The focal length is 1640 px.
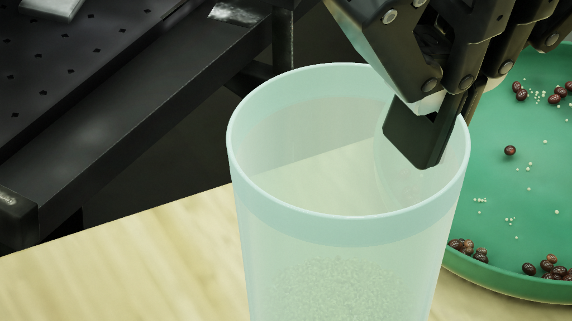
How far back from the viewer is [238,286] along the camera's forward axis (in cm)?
78.1

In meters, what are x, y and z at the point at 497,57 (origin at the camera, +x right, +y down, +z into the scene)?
(0.064, -0.031, 0.498)

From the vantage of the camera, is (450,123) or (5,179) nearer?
(450,123)

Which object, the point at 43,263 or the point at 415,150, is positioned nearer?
the point at 415,150

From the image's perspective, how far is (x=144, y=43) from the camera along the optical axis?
1027 millimetres

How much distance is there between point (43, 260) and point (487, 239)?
216mm

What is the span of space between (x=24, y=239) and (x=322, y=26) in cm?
141.1

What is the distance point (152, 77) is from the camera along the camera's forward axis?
1010 mm

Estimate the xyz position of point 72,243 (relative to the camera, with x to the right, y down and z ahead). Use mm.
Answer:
(-104, 40, 801)

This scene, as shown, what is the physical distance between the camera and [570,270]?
2.565 feet

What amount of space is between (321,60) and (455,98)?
1.686m

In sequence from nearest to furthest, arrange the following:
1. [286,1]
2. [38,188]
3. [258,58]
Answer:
[38,188] → [286,1] → [258,58]

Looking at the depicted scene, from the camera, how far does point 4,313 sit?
76.6cm

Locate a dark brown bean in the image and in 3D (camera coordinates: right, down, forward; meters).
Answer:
[562,91], at (0.148, -0.037, 0.880)

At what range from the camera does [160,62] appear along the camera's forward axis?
3.351ft

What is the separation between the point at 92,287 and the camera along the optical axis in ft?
2.557

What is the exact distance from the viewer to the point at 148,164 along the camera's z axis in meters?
2.028

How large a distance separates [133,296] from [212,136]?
129.7 centimetres
